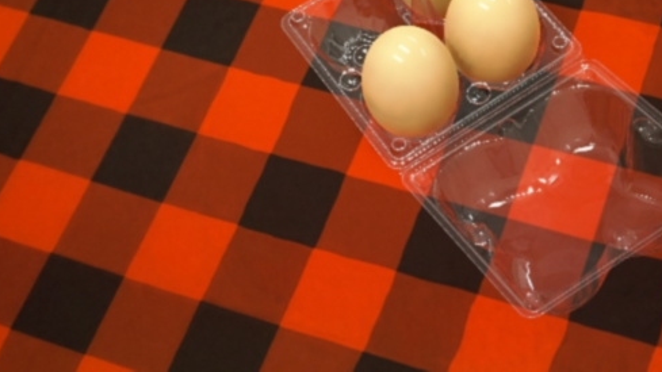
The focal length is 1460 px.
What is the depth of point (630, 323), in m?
0.628
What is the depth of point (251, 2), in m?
0.755
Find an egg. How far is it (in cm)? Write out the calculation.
Position in the image: (394, 96)
Edges: (361, 81), (458, 81)
Span in the image = 458 - 361 = 97 px
Actual span ≈ 4.4 cm
Distance = focal length * actual span / span in the image = 1460 * 4.4 / 97 = 66.2 cm
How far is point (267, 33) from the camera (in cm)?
74.2
